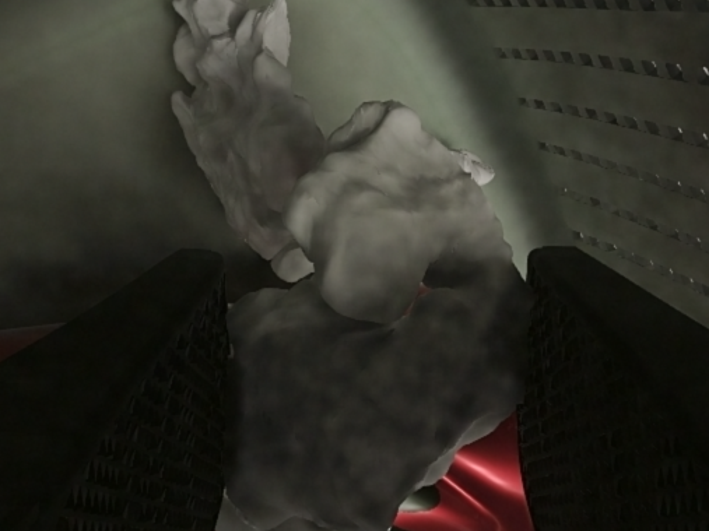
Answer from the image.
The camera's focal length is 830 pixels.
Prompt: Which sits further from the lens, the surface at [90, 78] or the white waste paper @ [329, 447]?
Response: surface at [90, 78]

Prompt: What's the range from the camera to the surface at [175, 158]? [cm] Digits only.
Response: 14.9

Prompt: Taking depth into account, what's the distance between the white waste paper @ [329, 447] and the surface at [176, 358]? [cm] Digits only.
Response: 1.7

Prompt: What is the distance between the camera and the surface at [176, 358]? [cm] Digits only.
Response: 6.6

